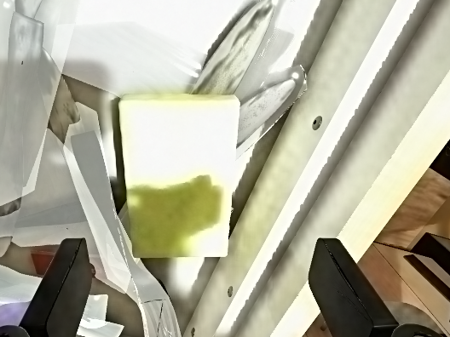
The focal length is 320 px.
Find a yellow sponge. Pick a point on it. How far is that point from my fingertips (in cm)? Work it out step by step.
Where the fingertips would meet: pixel (198, 240), depth: about 12.6 cm
Yellow sponge: pixel (167, 197), depth: about 20.8 cm
Ahead = object depth - fingertip depth = 20.8 - 12.6 = 8.2 cm
Right of the fingertips: about -1.6 cm
Down from the fingertips: about -1.6 cm
Distance = sqrt(ahead^2 + right^2 + down^2) = sqrt(8.2^2 + (-1.6)^2 + (-1.6)^2) = 8.5 cm
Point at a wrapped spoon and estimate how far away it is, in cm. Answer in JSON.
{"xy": [29, 29], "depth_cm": 17.6}
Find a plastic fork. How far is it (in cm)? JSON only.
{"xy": [110, 244], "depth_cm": 23.2}
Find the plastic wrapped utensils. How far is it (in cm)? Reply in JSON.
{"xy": [243, 64], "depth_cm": 18.2}
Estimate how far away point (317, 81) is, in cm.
18.7
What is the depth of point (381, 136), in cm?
14.8
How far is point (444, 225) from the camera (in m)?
1.15
